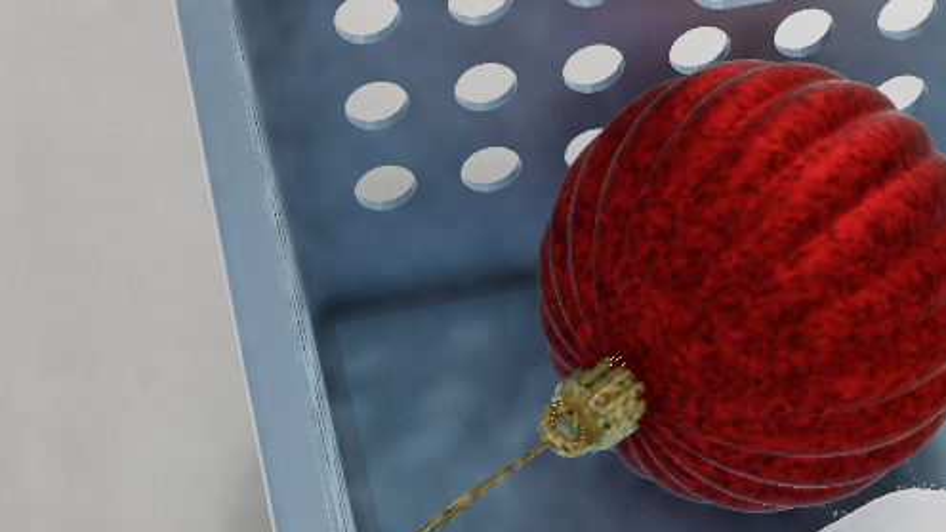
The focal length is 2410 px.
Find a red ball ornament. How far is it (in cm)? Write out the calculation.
Location: (809, 328)
Edges: (629, 101), (692, 501)
Size in pixels = √((692 - 629)² + (501 - 101)²) = 405 px
Physical size ≈ 5.1 cm
Depth = focal length · physical size / size in pixels = 2410 · 5.1 / 405 = 30.3 cm
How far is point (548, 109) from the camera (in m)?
0.328
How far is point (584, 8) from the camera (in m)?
0.316
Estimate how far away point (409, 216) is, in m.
0.337
